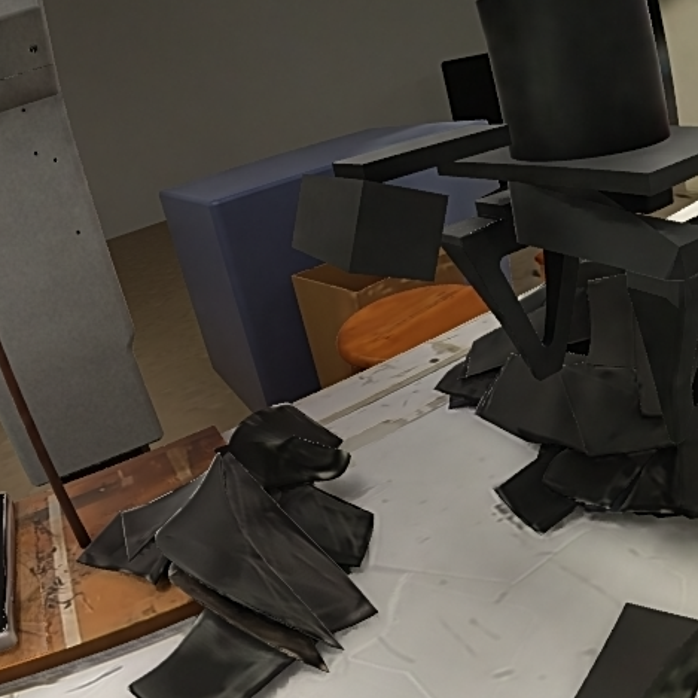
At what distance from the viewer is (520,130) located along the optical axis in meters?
0.18

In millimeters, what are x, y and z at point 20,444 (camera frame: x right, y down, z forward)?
(-346, 110, 578)

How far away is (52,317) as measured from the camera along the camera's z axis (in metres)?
0.56

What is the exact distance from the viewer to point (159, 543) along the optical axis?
27.8cm

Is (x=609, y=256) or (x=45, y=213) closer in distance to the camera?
(x=609, y=256)

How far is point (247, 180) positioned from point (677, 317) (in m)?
1.74

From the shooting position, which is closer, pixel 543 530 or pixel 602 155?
pixel 602 155

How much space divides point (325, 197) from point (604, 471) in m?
0.24

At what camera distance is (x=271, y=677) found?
25.0cm

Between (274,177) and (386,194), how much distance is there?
1614 millimetres

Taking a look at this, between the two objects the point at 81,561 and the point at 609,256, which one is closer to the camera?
the point at 609,256

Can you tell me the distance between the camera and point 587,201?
6.37 inches

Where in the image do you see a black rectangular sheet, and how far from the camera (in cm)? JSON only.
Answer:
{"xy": [195, 683], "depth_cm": 25.1}

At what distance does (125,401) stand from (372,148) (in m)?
1.40

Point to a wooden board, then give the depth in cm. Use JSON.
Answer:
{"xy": [60, 627], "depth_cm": 28.5}

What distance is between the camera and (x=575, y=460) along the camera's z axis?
0.33 meters

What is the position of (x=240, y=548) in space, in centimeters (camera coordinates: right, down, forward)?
(-5.2, 10.0, 29.0)

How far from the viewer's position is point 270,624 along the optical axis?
26.8 cm

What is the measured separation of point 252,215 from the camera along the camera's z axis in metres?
1.59
